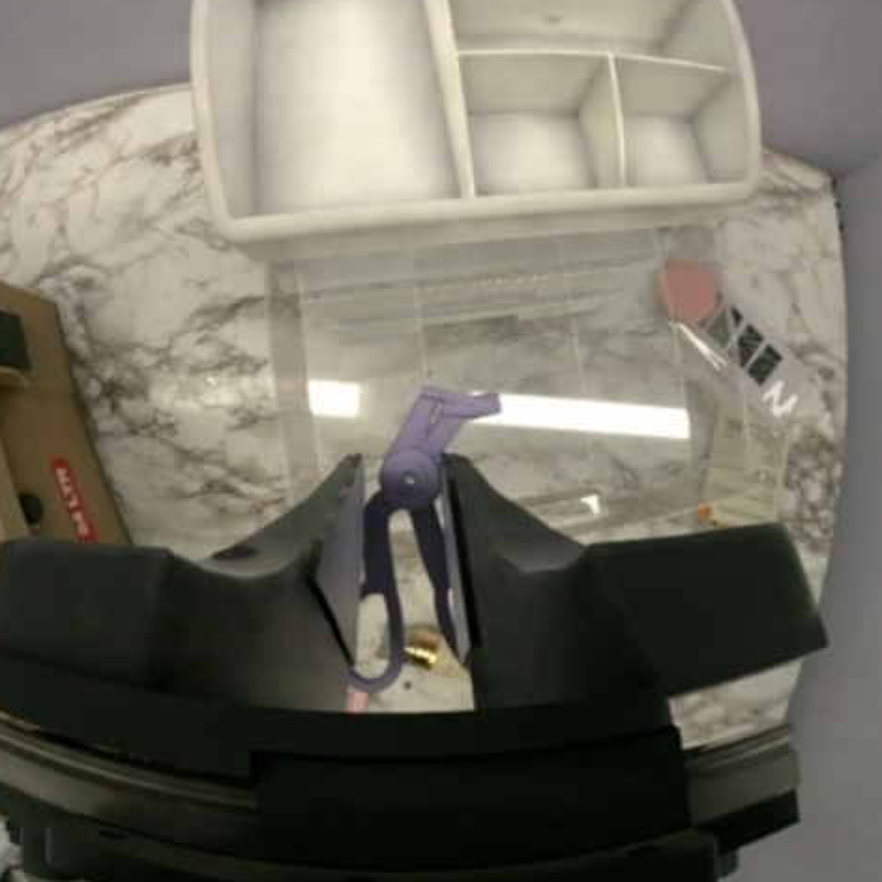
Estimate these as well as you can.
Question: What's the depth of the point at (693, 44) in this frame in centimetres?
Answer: 16.7 centimeters.

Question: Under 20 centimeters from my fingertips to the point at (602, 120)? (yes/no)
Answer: Yes.

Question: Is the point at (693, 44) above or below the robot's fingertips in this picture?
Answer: Above.

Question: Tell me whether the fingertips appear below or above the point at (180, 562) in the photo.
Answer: Above.

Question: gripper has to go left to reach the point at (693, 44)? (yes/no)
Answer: No.

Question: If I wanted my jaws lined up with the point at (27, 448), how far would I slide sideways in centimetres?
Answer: 29.9 centimeters to the left.

